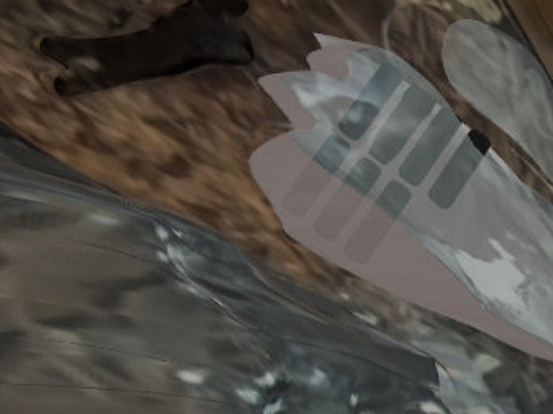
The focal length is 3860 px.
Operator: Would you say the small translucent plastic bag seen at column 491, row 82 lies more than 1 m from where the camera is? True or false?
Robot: true
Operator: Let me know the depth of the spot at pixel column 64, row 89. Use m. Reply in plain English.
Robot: About 2.33 m.
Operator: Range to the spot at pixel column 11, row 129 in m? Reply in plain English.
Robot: The depth is 2.28 m.
